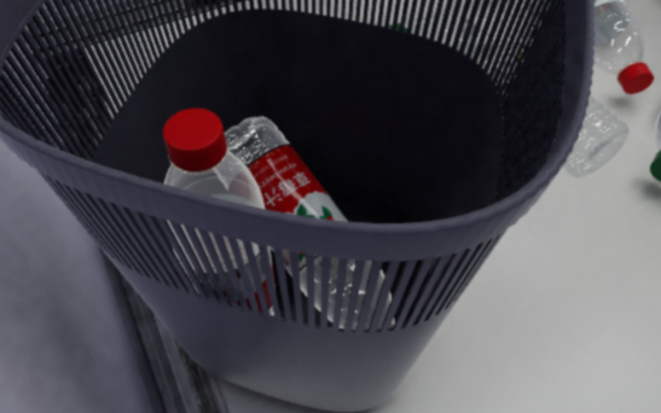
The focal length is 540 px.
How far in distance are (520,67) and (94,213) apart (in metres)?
0.24

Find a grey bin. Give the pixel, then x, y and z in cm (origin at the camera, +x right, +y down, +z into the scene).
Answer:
(432, 106), at (7.7, -7.6, 41.3)

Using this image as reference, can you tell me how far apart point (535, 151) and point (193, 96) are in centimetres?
26.4

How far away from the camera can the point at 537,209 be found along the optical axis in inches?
21.20

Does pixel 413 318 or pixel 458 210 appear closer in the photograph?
pixel 413 318

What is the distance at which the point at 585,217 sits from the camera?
1.751 feet

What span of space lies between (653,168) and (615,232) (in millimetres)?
75

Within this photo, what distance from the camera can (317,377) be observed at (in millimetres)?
335

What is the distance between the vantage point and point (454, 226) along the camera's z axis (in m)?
0.16

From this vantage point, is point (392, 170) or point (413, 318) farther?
point (392, 170)

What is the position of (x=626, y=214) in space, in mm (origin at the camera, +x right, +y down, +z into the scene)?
(289, 8, 537)

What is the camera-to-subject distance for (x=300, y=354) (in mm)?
298

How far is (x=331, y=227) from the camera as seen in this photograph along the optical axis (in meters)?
0.16

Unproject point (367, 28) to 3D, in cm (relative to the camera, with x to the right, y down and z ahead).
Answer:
(2.7, -12.6, 38.6)

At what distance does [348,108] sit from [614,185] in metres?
0.30

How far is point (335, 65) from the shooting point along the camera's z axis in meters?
0.42

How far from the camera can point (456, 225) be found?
16.5 cm

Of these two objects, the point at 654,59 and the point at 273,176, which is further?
the point at 654,59
